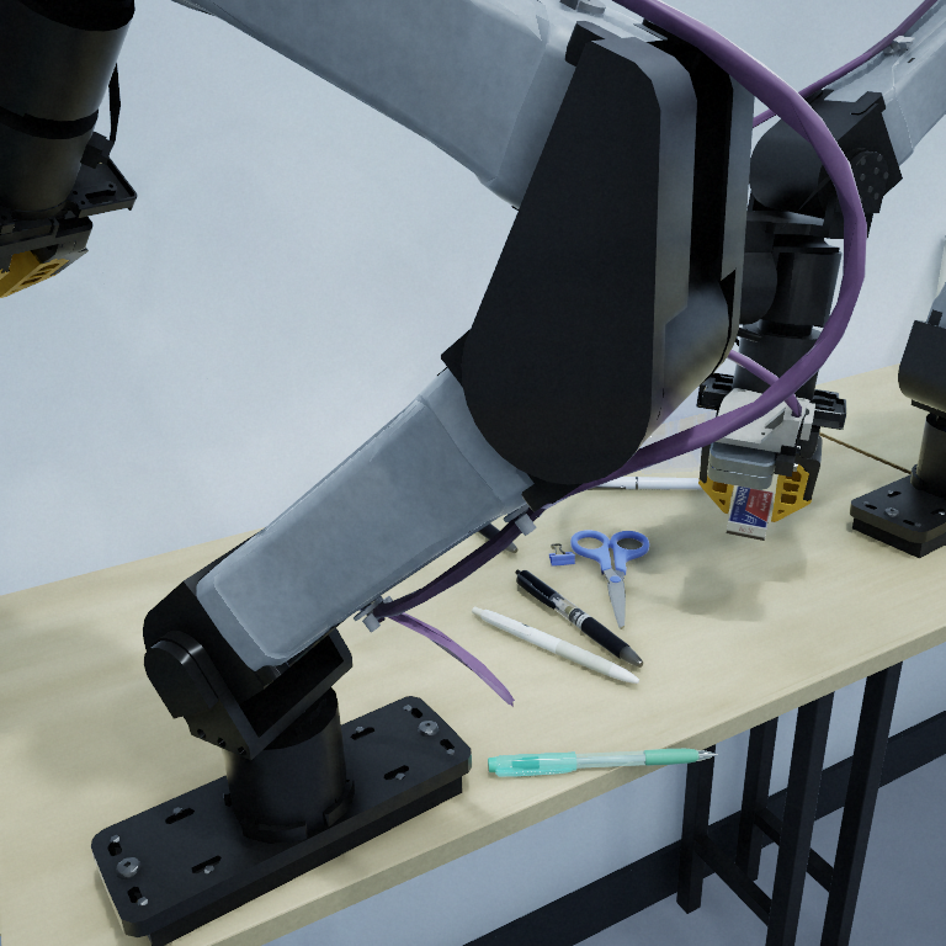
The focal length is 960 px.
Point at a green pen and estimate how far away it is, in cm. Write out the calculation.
Position in the image: (499, 764)
Endpoints: (487, 766), (715, 755)
Size in pixels = sqrt((715 - 487)^2 + (766 - 755)^2) = 228 px
Actual size: about 13.5 cm
Depth = focal length * actual size / size in pixels = 960 * 13.5 / 228 = 56.8 cm
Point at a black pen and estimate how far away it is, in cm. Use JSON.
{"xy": [586, 626], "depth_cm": 68.7}
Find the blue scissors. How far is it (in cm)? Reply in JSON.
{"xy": [617, 585], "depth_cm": 74.5}
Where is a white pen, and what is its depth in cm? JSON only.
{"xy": [514, 626], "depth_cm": 69.0}
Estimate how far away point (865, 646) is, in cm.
67.2
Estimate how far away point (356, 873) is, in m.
0.507
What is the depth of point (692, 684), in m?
0.641
